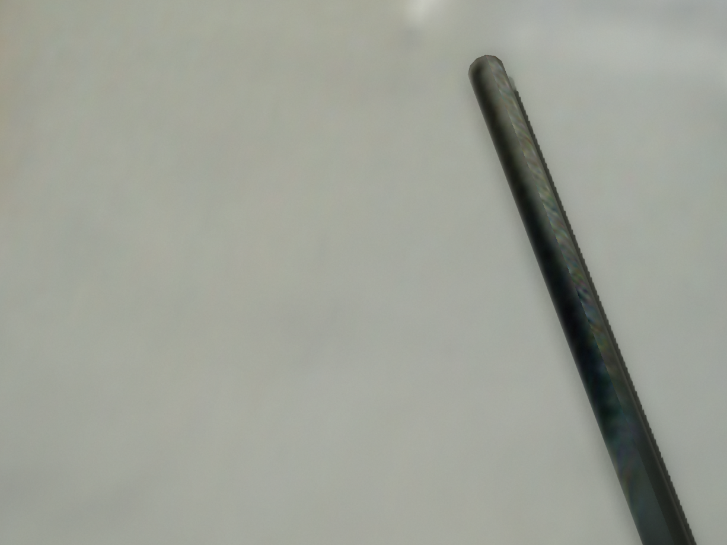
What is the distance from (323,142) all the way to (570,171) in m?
0.06

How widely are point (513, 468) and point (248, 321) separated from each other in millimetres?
74

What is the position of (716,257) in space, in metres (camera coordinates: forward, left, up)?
(0.595, -0.077, 0.003)

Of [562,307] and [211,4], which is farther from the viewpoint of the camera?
[211,4]

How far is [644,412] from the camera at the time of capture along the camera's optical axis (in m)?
0.56

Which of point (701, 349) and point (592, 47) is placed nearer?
point (701, 349)

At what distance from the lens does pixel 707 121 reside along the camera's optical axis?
2.083 feet

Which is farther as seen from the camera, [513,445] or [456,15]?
[456,15]

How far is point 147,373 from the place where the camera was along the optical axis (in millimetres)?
574

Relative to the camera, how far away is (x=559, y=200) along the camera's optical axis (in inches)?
24.17

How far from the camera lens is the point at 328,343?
57.9cm

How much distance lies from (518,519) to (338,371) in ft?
0.19

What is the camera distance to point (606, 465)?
545 mm

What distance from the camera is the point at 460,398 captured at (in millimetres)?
563

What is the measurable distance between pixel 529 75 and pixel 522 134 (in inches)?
1.53

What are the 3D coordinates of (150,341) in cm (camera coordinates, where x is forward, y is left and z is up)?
(58.2, 4.5, -1.5)

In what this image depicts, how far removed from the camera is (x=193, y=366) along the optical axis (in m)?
0.57
